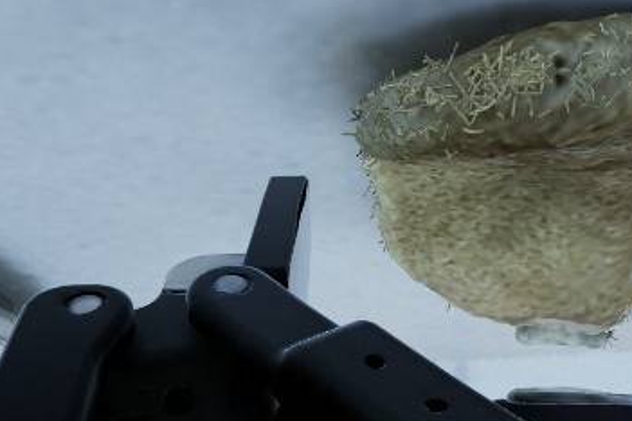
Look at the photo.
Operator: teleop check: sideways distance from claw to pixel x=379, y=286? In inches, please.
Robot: 1 to the left
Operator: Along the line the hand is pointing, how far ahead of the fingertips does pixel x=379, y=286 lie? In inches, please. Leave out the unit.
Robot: 4
